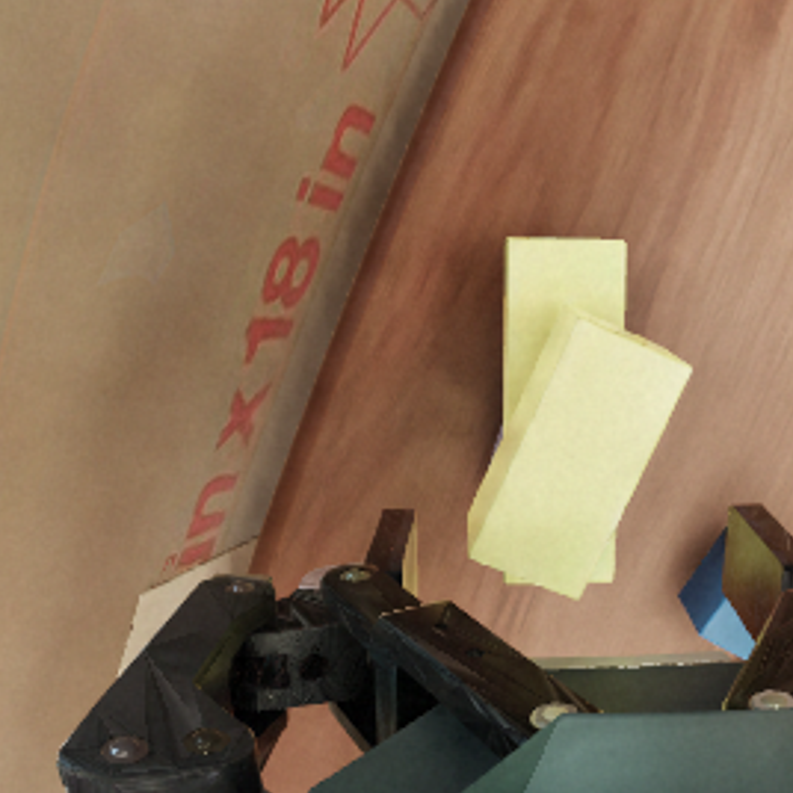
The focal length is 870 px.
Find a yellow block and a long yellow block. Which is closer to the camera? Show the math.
Yellow block: pixel (587, 430), depth ≈ 18.8 cm
Long yellow block: pixel (528, 279), depth ≈ 21.1 cm
Compare the depths: 18.8 < 21.1
Closer to the camera: yellow block
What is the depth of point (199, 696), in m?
0.100
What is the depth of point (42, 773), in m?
0.224
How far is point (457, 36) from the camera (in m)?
0.249
